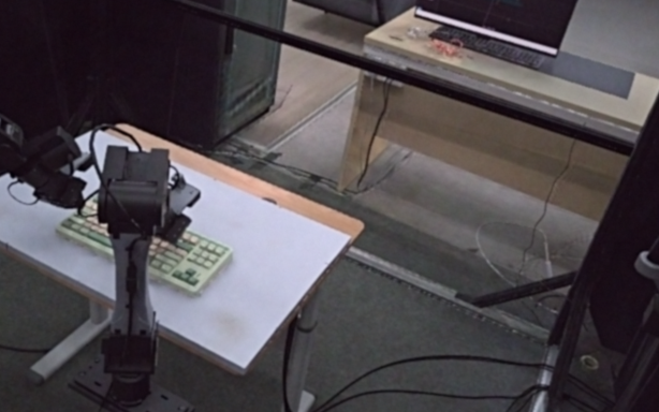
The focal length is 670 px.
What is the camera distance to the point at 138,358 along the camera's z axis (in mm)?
1096

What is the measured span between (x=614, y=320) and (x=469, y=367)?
1.832 ft

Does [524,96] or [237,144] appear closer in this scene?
[524,96]

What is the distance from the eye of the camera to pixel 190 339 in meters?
1.284

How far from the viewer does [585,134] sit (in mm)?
2038

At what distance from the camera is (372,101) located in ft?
9.100

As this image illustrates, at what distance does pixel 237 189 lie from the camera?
5.666ft

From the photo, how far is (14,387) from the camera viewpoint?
1.935 metres

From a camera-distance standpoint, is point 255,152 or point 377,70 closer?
point 377,70

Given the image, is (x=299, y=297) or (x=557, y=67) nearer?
(x=299, y=297)

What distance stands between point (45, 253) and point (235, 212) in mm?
448

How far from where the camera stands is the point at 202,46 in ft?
9.427

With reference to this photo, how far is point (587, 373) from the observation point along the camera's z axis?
2.375 m

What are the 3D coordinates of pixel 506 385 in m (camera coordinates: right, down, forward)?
(0.587, 0.598, 2.266)

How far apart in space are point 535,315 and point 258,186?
1.339 meters

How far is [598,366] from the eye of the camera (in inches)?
93.80

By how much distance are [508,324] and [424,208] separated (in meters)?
0.768

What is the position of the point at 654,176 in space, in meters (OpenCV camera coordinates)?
(1.020, -0.093, 2.136)

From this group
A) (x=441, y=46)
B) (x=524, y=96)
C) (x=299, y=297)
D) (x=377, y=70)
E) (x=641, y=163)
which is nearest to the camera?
(x=299, y=297)

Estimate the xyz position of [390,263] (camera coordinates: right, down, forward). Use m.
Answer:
(0.243, 0.230, 2.700)

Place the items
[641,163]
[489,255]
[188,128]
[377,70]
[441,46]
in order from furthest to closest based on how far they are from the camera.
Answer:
1. [188,128]
2. [489,255]
3. [441,46]
4. [377,70]
5. [641,163]

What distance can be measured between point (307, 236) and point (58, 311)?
3.505ft

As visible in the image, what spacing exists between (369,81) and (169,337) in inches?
66.37
